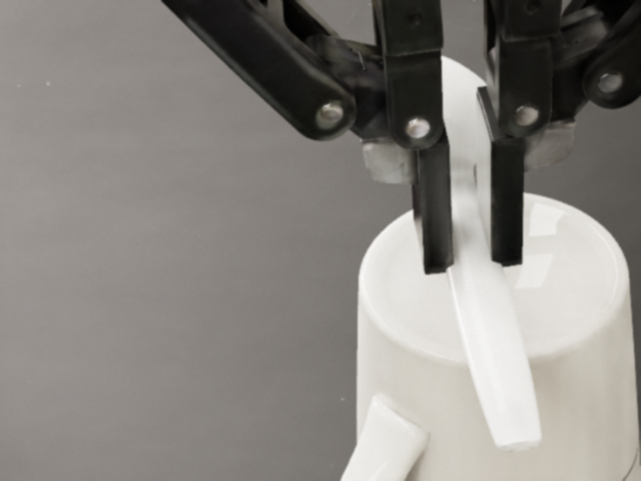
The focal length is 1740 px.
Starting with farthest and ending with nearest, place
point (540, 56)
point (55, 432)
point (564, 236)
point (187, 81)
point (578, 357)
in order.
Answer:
point (187, 81) → point (55, 432) → point (564, 236) → point (578, 357) → point (540, 56)

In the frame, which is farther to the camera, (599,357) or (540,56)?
(599,357)

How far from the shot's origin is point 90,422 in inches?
23.38

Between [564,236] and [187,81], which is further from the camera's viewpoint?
[187,81]

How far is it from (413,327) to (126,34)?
1.281 feet

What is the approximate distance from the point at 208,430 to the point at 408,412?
6.50 inches

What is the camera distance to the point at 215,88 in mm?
746

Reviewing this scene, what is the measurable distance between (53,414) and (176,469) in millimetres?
53

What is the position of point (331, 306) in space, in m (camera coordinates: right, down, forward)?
(0.004, 0.024, 0.630)

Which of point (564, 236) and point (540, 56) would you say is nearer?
point (540, 56)

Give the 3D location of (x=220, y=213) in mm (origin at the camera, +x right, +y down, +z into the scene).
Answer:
(-39, -10, 678)

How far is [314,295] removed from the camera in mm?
636

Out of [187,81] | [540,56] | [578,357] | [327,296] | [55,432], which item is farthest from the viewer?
[187,81]

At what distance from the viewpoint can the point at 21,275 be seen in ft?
2.16

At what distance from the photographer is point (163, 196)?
68.9 centimetres

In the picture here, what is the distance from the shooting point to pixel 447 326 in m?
0.43

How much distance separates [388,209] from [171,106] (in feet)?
0.40

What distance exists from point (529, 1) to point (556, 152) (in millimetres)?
47

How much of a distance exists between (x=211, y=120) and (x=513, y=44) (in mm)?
381

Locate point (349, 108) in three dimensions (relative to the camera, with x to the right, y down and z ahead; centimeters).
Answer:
(0.6, -2.8, 36.2)

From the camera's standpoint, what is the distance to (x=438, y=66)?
0.36 m

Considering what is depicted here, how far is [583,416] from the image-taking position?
430mm

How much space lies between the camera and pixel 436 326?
429 mm
